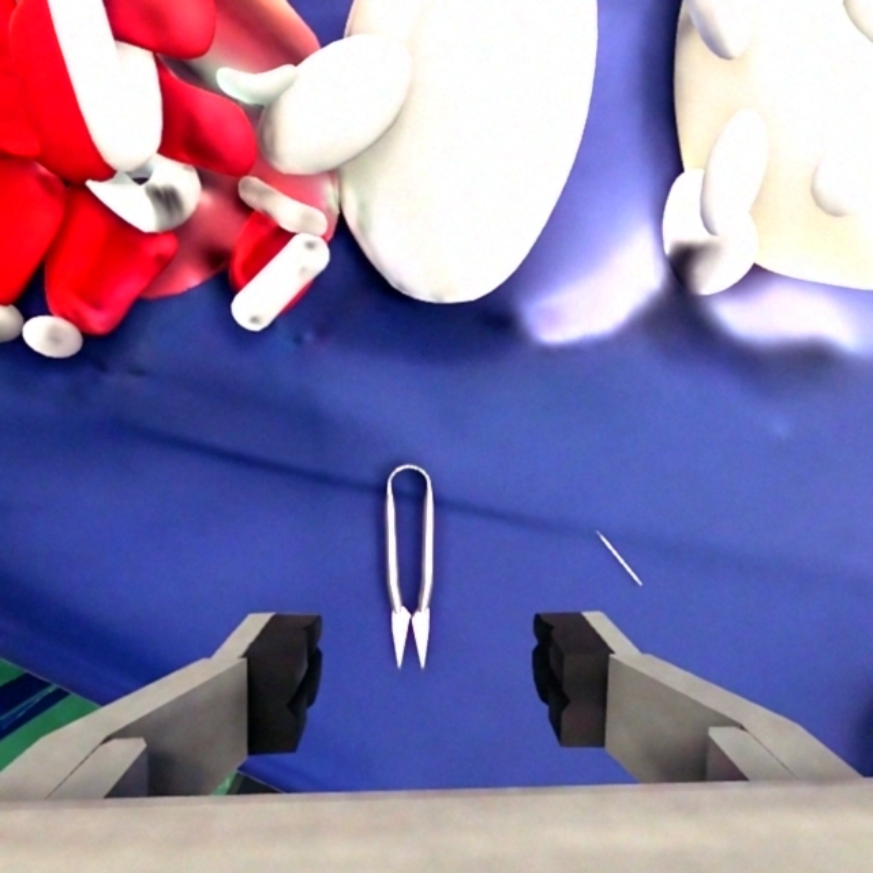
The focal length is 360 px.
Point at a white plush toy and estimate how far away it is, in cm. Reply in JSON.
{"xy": [491, 113], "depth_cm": 11.0}
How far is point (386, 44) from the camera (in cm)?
11.4
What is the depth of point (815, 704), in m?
0.186
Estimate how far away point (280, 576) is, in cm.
16.8
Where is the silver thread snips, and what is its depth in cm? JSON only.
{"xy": [420, 619], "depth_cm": 16.7}
